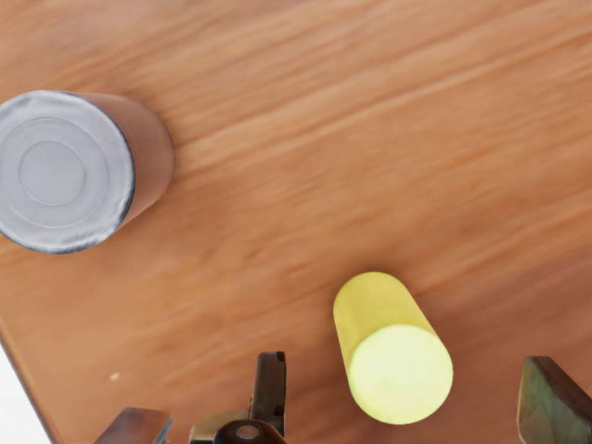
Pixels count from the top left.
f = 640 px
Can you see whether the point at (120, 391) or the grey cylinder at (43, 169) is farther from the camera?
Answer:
the point at (120, 391)
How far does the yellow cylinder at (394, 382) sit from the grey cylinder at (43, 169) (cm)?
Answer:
11 centimetres
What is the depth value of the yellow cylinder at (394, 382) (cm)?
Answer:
18 centimetres
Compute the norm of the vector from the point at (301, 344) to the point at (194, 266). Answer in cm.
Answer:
5 centimetres
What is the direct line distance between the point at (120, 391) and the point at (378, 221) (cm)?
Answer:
12 centimetres
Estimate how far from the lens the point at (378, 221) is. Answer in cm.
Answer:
23 centimetres
